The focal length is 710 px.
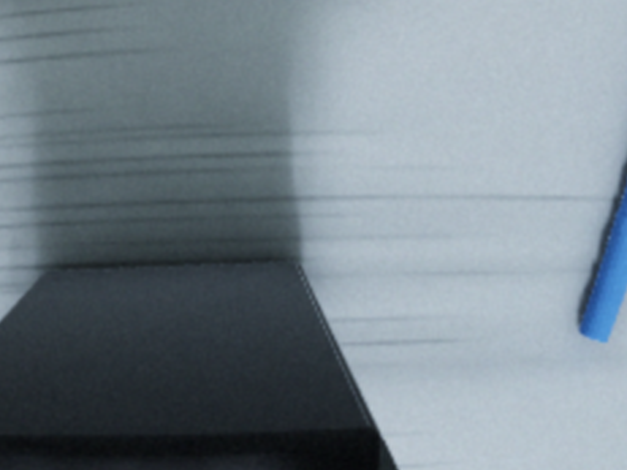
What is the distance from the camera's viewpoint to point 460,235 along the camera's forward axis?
240 millimetres

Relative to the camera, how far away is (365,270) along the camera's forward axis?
0.24 meters

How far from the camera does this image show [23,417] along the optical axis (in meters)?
0.12

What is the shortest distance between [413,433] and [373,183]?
0.09 metres

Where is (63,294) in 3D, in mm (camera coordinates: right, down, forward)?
(-71, 17, 194)

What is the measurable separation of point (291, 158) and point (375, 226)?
0.04 m

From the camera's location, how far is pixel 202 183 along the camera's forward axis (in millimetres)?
226

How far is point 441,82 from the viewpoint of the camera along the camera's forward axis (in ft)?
0.75

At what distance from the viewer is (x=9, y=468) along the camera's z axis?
107 mm

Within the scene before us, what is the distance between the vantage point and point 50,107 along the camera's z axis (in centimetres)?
21.4

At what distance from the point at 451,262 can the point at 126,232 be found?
0.11 m

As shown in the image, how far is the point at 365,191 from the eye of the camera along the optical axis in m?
0.23

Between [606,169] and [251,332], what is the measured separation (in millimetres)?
152

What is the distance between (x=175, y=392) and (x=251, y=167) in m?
0.11

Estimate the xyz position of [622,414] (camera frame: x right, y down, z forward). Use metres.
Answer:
(0.127, 0.068, 0.264)

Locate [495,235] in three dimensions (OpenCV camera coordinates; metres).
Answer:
(0.063, -0.001, 0.242)

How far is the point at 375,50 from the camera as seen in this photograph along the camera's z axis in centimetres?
22.5

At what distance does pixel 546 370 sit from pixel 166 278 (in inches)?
5.69
